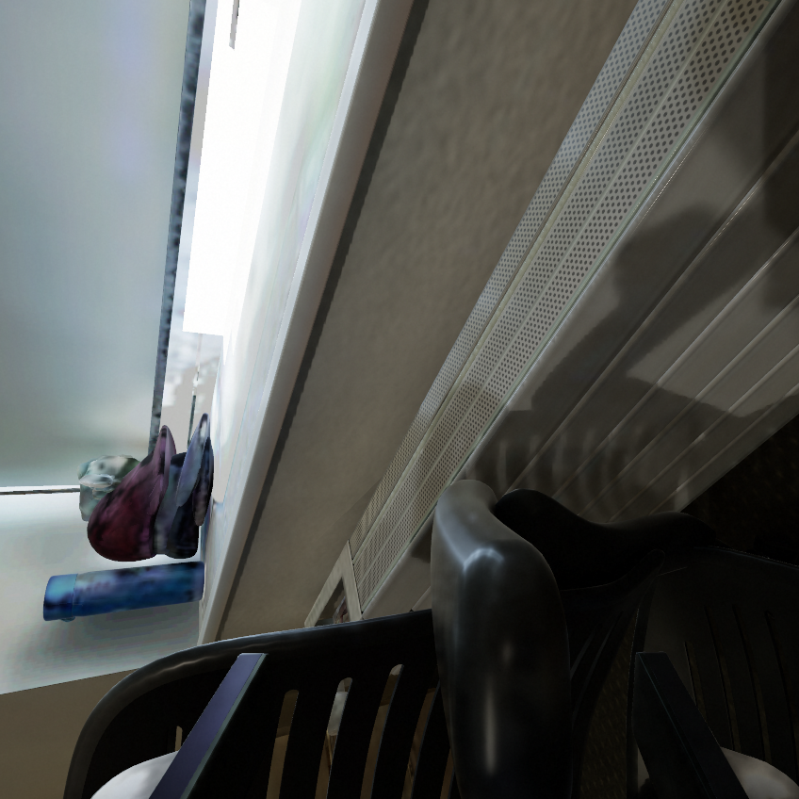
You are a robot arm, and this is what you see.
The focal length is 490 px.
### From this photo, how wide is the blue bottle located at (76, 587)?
I'd put it at 2.7 inches.

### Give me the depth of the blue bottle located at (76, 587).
31.3 inches.

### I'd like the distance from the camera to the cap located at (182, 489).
I'd say 32.4 inches.

